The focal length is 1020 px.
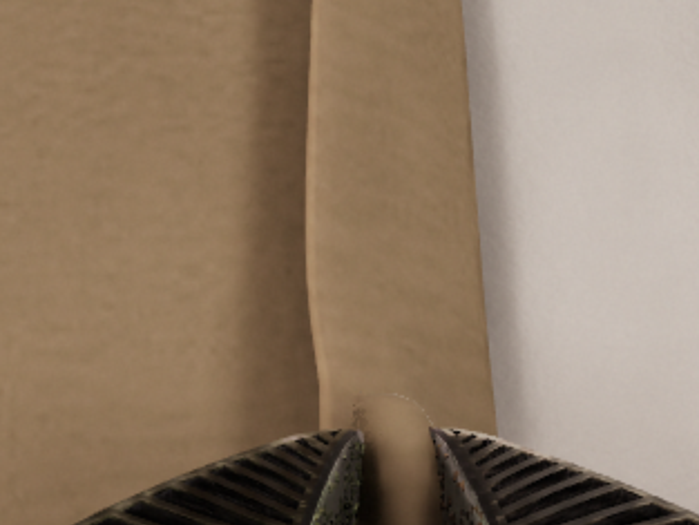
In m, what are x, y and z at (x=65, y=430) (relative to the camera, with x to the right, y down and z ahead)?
(-0.049, 0.029, 0.177)

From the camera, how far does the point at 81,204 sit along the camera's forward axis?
199 millimetres

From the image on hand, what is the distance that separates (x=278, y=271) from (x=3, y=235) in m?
0.052

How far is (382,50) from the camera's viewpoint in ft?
0.641

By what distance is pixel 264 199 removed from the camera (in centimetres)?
20.0

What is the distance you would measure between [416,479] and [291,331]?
2.64 inches

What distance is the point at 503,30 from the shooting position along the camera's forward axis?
233 millimetres

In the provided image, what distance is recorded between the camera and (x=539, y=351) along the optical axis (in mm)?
195

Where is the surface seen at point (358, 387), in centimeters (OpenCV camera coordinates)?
(0.1, 1.8, 14.5)

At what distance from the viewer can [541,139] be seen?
0.219m

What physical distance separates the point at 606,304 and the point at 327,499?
0.107 meters

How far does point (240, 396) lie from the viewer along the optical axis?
0.593 feet

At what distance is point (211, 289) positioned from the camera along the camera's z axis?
191 millimetres

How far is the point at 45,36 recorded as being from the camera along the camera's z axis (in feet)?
0.712

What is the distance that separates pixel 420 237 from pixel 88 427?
0.220 feet

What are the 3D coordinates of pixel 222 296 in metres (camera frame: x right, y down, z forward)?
(-0.023, 0.007, 0.190)
